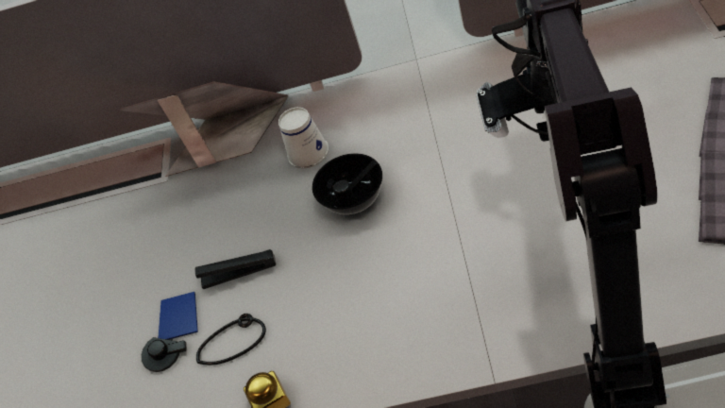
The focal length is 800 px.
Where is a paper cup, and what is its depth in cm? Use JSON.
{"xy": [301, 144], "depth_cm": 138.0}
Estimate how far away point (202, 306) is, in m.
1.276
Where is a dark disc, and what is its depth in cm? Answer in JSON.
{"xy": [158, 362], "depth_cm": 122.0}
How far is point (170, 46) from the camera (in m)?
1.428
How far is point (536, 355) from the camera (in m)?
1.079
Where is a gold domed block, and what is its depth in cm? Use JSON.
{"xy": [261, 384], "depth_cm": 110.1}
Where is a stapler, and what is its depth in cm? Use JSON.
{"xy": [210, 271], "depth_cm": 127.3}
